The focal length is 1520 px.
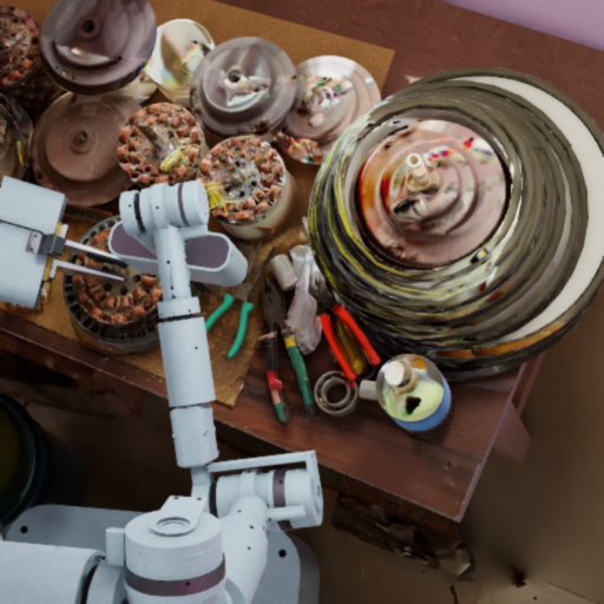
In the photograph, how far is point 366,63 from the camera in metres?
2.10

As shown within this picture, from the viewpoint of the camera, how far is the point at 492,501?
2.63m

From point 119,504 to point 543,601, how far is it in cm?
78.6

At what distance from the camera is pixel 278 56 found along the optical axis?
6.670 ft

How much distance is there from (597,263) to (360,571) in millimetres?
986

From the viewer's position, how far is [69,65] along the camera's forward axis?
2.04 metres

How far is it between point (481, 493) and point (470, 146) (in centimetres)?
97.4

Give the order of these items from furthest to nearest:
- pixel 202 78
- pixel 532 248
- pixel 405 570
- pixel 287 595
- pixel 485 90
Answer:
pixel 405 570, pixel 287 595, pixel 202 78, pixel 485 90, pixel 532 248

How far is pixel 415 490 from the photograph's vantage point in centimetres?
193.7

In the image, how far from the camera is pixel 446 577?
2.62 metres

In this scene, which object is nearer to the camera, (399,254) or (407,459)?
(399,254)

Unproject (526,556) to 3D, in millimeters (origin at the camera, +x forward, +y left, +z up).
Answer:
(2595, -385, -435)

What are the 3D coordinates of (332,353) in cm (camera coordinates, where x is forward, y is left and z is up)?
(199.8, -4.0, -6.8)

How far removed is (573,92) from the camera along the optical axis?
6.646 ft

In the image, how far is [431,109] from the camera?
6.059 feet

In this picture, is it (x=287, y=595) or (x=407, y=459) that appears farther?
(x=287, y=595)

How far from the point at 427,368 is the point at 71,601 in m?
0.62
